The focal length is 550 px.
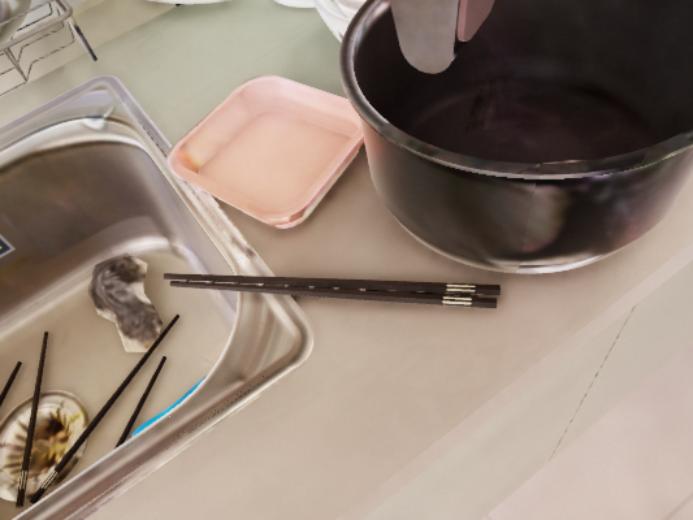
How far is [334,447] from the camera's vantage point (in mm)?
325

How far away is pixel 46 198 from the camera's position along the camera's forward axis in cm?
59.9

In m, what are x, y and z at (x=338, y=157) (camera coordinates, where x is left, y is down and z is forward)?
(0.006, -0.078, 0.421)

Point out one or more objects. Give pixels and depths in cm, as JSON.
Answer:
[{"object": "dark grey crumpled scrap", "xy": [115, 293], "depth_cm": 62.0}, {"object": "pink tray", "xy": [298, 135], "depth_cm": 48.4}, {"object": "chopstick", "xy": [313, 281], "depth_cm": 38.4}, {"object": "wire dish rack", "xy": [64, 16], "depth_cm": 47.5}]

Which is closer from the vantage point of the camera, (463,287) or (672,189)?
(672,189)

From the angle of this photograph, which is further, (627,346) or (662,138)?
(627,346)

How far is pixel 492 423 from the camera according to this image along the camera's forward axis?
1.642 ft

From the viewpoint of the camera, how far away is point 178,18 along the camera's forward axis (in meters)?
0.64

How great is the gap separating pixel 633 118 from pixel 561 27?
0.295 feet

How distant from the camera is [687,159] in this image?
0.971 ft

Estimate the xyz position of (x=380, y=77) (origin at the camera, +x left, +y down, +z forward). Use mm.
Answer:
(-25, -138, 417)

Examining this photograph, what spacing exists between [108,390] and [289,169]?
0.34 metres

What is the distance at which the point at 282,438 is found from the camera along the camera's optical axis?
33.3cm

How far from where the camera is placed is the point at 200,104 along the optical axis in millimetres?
537

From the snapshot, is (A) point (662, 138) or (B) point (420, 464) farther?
(A) point (662, 138)

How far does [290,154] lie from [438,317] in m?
0.20

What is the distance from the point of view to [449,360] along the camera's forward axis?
347mm

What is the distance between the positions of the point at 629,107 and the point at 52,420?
64.3 centimetres
